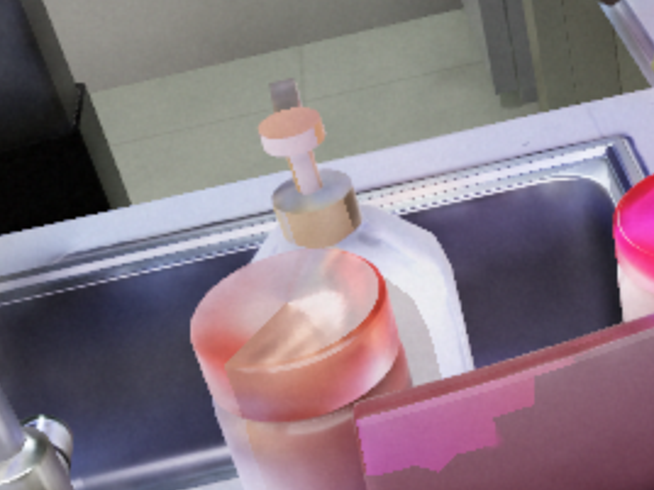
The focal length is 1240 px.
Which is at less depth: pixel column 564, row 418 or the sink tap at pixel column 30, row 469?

Pixel column 564, row 418.

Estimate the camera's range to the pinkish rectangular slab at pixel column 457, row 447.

0.435 m.

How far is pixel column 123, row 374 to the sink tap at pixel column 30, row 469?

0.397 m.

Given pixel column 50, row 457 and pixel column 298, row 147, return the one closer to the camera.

Pixel column 298, row 147.

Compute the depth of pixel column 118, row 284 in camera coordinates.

1.082 m.

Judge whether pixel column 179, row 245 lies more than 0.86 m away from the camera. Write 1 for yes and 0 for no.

1

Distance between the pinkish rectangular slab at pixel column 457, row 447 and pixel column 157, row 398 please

0.735 m.

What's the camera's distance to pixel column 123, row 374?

1.126 m.

